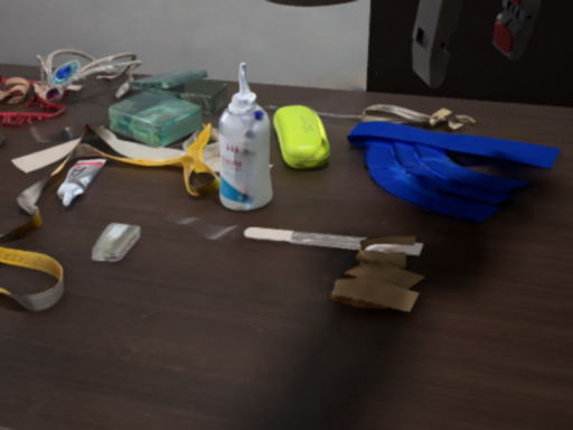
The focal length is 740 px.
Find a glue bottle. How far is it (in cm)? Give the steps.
Pixel: (252, 162)
Edge pixels: (242, 112), (246, 210)
Apparent size = √((246 - 242)² + (210 - 112)²) = 98 px
True size ≈ 11.9 cm
Depth = focal length · true size / apparent size = 740 · 11.9 / 98 = 89.9 cm
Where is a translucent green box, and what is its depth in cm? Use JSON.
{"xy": [151, 127], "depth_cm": 103.7}
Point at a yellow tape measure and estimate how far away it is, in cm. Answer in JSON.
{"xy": [29, 195], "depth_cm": 90.1}
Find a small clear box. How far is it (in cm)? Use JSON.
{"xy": [109, 248], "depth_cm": 79.3}
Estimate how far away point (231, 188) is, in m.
0.88
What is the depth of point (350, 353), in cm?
66.4
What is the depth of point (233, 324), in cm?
70.1
